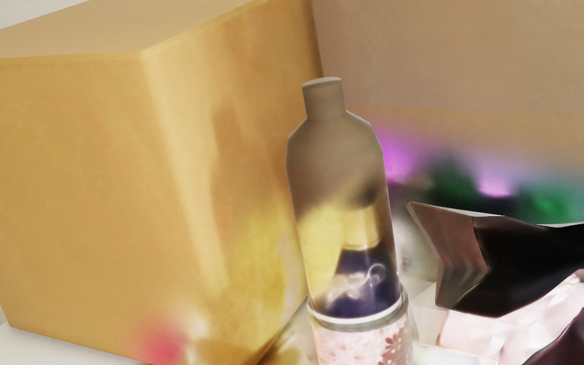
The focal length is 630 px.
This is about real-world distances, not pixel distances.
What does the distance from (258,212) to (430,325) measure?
186 millimetres

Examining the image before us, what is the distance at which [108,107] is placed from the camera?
49.6cm

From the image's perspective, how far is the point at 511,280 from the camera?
0.389 meters

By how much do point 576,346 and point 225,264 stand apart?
0.283 meters

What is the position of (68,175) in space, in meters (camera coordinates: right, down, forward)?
(-0.196, -0.006, 0.558)

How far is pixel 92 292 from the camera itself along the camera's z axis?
0.626 metres

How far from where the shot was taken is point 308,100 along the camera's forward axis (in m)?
0.465

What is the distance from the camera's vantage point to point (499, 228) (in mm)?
375

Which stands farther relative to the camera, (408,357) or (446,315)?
(408,357)

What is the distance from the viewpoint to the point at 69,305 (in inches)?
25.89

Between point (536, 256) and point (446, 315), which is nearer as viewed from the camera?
point (536, 256)

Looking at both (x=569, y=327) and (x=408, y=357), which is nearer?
(x=569, y=327)

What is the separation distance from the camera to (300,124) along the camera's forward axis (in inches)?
19.05

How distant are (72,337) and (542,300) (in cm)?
48.9

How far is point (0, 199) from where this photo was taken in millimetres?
628

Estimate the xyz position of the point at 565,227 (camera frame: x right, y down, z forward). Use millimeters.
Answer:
(154, 25, 357)

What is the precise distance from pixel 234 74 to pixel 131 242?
173 millimetres
